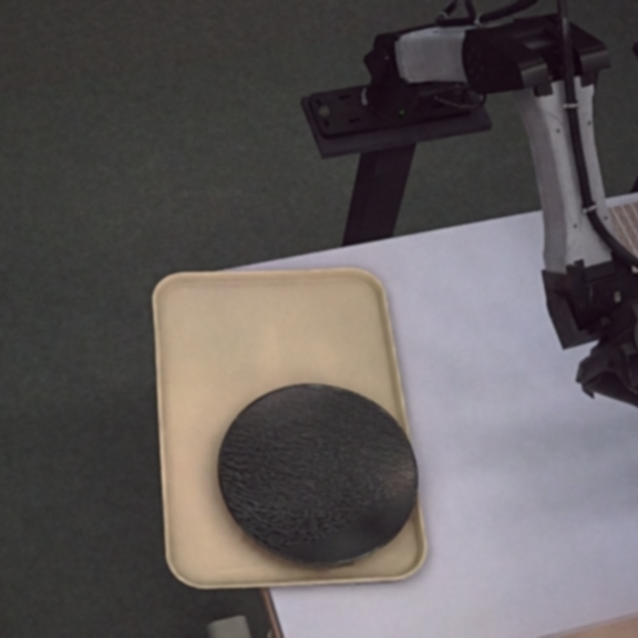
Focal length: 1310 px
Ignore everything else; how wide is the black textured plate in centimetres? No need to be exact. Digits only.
21
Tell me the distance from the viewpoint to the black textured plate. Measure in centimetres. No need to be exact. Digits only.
138
